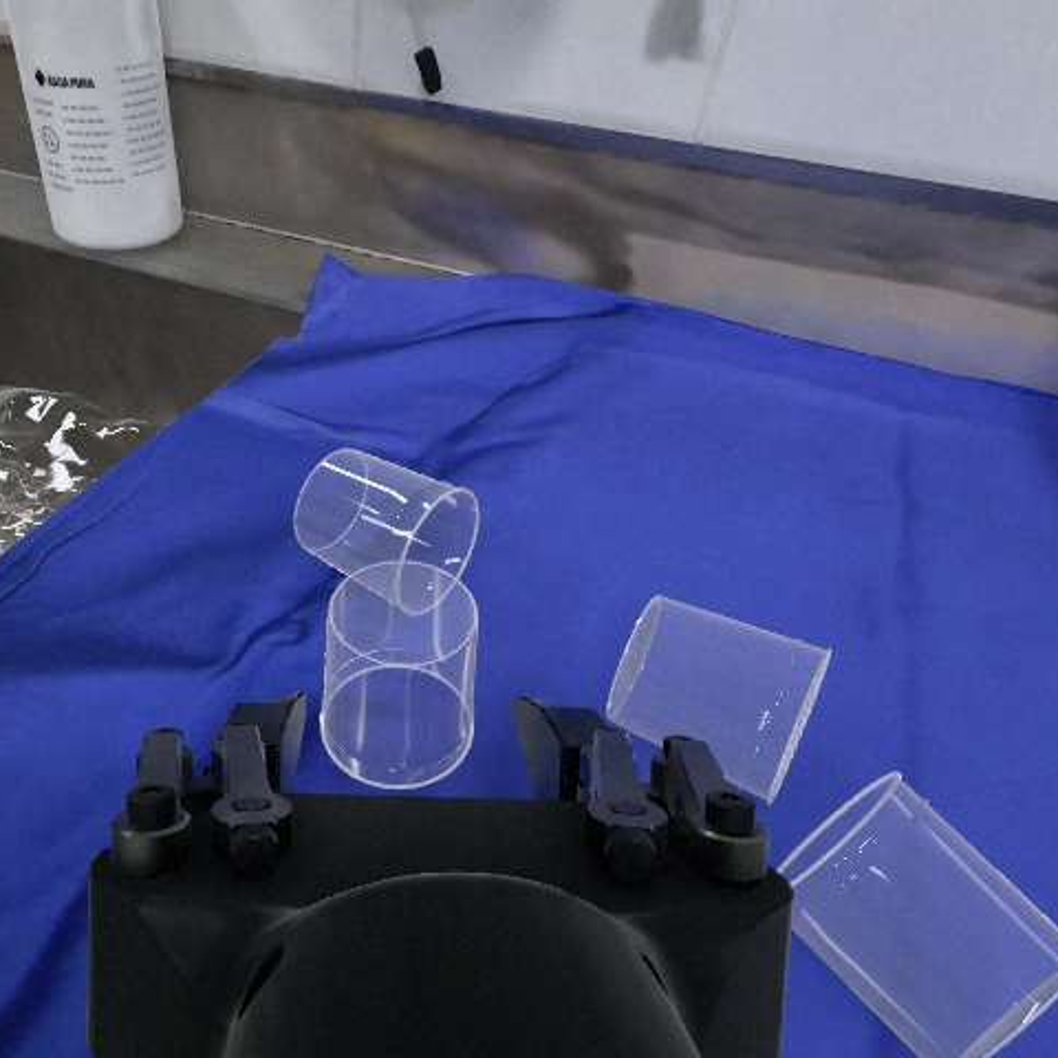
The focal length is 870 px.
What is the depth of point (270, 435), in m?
0.41
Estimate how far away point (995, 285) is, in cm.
44.4
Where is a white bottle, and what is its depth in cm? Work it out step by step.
Position in the image: (76, 54)
Opposite edges: (31, 129), (169, 112)
Apparent span = sqrt((169 - 31)**2 + (129 - 112)**2) = 139 px
Physical span ~ 8.5 cm
Distance = focal length * physical span / apparent span = 870 * 8.5 / 139 = 53.2 cm
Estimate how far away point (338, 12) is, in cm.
50.3
